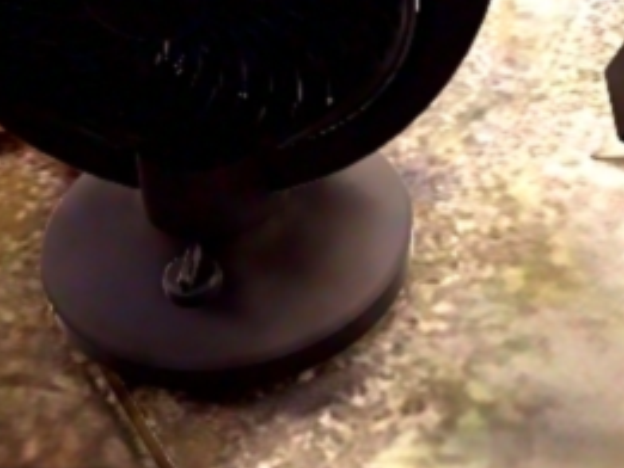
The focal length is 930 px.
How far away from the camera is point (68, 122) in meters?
0.409

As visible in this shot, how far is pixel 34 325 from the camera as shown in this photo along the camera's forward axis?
1.475 feet

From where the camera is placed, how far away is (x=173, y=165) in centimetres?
40.5

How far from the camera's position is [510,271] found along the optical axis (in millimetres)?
450

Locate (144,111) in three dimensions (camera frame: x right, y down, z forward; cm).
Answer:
(-7.8, -5.8, 42.6)

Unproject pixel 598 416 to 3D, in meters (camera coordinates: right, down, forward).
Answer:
(0.114, 0.073, 0.388)

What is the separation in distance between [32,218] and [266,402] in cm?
19.0

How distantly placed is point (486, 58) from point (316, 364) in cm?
25.8

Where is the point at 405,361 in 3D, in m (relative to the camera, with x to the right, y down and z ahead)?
(0.040, 0.056, 0.416)

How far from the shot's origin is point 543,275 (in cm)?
44.6

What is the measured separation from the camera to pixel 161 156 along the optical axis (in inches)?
16.16

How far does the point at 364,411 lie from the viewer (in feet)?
1.307

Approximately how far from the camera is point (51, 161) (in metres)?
0.546

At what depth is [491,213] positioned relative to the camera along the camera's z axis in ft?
1.573

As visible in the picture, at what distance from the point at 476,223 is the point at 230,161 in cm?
14.0

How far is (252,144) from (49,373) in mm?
144

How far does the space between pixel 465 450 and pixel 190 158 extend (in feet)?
0.548
